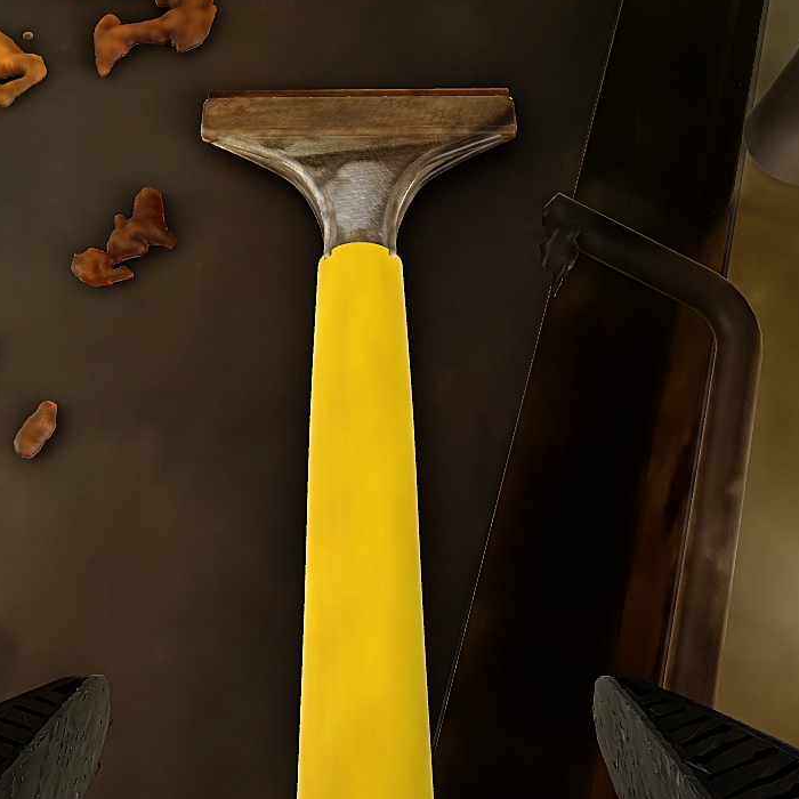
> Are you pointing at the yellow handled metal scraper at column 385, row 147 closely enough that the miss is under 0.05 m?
No.
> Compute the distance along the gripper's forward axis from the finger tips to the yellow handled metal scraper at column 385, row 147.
12.0 cm.
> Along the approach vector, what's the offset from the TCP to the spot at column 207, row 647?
5.3 cm.
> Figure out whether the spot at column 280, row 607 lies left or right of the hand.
Left.
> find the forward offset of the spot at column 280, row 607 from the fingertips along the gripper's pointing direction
5.8 cm.
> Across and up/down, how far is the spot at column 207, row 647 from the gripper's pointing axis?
3.8 cm to the left, 3.4 cm down.
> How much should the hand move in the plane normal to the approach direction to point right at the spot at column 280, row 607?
1.9 cm to the left, 2.6 cm down.
